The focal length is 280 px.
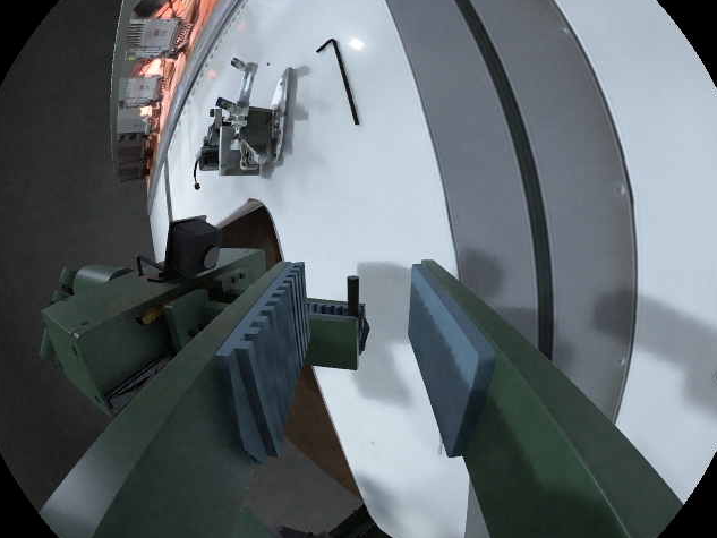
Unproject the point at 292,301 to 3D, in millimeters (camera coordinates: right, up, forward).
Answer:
(-15, -7, 61)

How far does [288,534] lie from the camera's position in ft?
1.193

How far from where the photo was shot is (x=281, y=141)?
12.47 inches

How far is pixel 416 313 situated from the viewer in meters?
0.070

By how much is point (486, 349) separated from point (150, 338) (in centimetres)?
13.6

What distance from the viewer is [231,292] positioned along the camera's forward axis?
14.0 centimetres

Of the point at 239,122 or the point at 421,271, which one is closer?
the point at 421,271

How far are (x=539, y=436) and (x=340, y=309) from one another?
0.108 meters

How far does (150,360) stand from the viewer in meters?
0.101

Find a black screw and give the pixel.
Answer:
(355, 289)

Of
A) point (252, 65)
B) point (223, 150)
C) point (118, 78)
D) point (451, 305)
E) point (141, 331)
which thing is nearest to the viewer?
point (451, 305)

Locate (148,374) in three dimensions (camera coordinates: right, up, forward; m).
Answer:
(-0.096, -0.048, 0.095)

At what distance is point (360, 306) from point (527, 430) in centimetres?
10.3

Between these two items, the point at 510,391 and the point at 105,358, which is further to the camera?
the point at 105,358

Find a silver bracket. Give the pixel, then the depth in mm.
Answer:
(232, 155), 333 mm

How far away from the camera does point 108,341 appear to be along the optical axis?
0.078 metres

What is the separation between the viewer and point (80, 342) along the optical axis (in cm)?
6.5

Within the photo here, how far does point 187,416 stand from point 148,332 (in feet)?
0.371

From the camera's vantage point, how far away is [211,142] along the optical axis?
0.392 m
